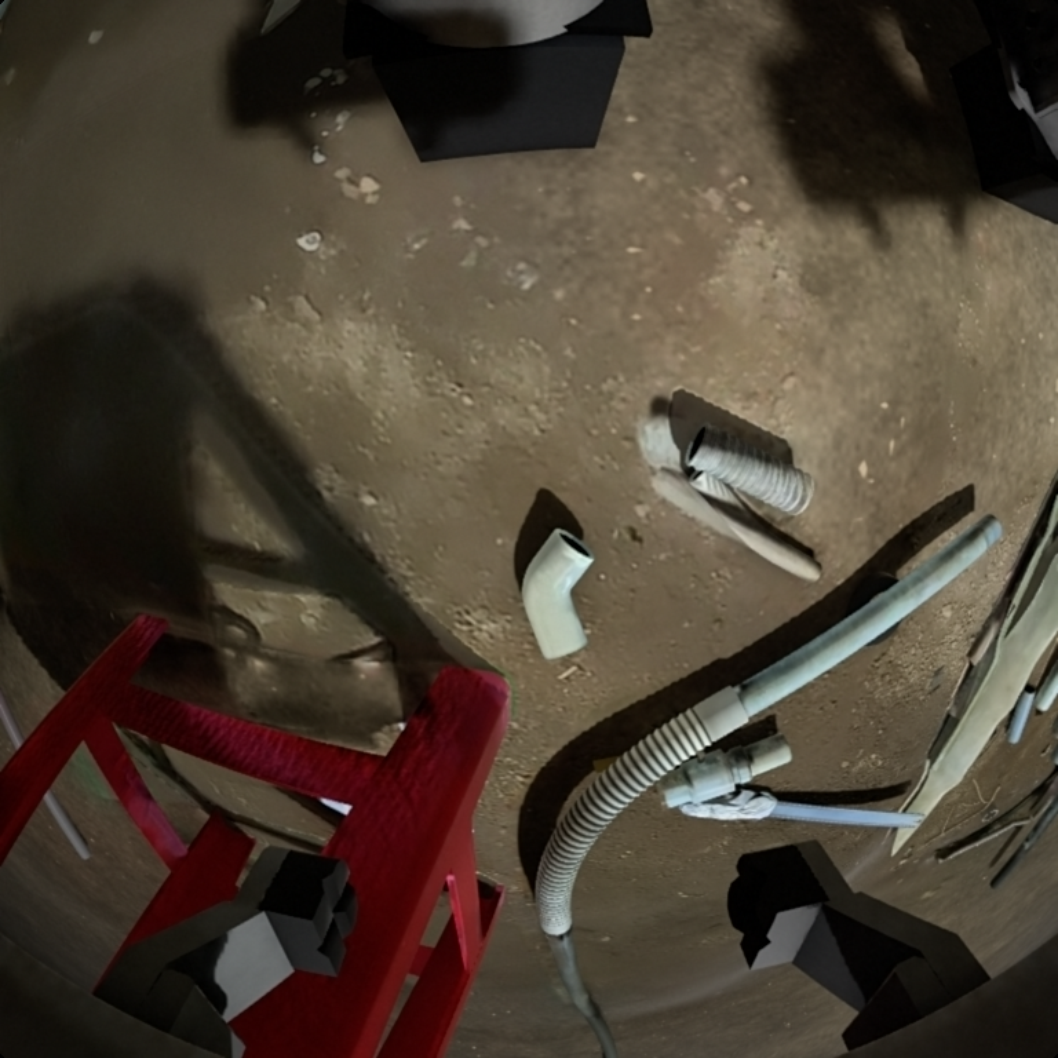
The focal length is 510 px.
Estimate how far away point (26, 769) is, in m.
0.23
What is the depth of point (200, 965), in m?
0.04
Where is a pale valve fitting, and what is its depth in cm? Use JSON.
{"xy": [699, 772], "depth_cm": 40.4}
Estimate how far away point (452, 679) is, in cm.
38.9
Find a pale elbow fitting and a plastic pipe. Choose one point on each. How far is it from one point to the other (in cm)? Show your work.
Pale elbow fitting: pixel (559, 575), depth ≈ 35.6 cm
Plastic pipe: pixel (880, 616), depth ≈ 36.3 cm
Gap across the image ≈ 28.2 cm
Depth gap = 36.3 − 35.6 = 0.7 cm
Straight-line distance = √(gap across the image² + depth gap²) = √(28.2² + 0.7²) = 28.2 cm
